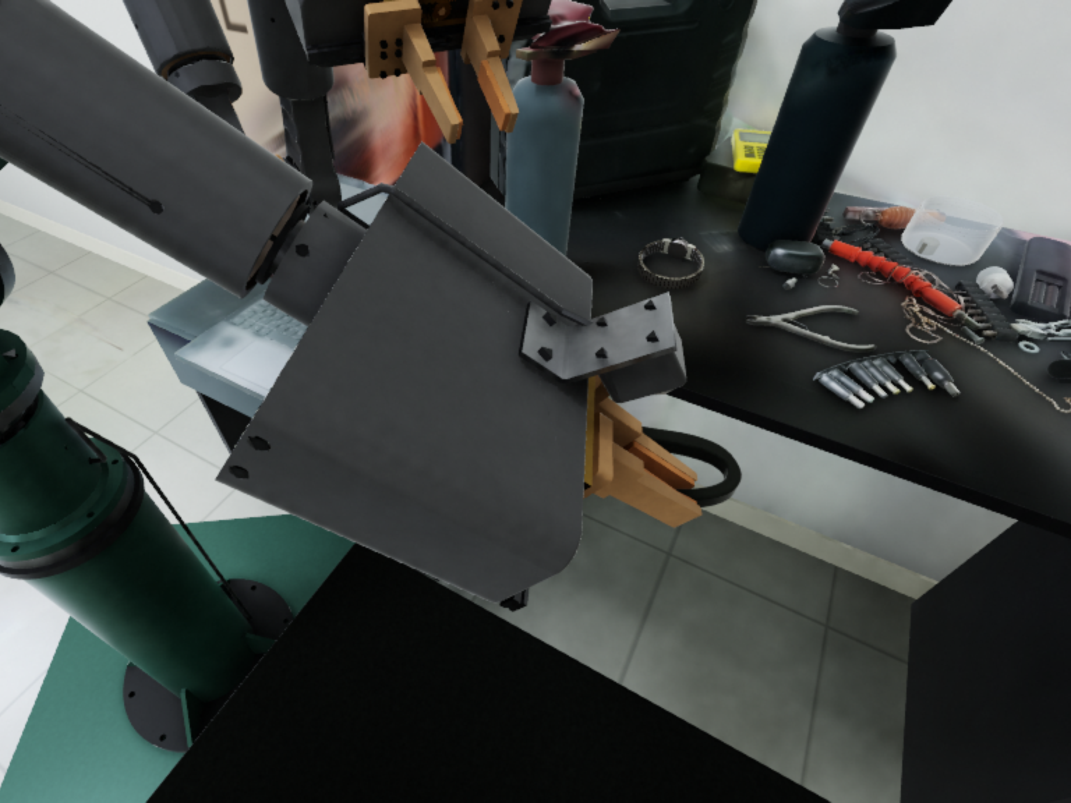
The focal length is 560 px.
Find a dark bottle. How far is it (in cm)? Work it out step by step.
Position in the image: (796, 186)
Edge pixels: (775, 120), (850, 154)
Size in pixels = √((850 - 775)² + (154 - 120)²) = 82 px
True size ≈ 8.3 cm
Depth = focal length × true size / size in pixels = 560 × 8.3 / 82 = 56.7 cm
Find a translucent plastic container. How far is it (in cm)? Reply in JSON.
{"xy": [947, 230], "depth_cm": 61.7}
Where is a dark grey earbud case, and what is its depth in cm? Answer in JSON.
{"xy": [790, 254], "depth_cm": 61.3}
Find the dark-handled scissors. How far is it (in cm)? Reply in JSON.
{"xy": [681, 442], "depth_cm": 24.5}
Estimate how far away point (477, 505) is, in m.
0.14
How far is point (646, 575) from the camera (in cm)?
120.4
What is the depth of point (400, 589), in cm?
75.2
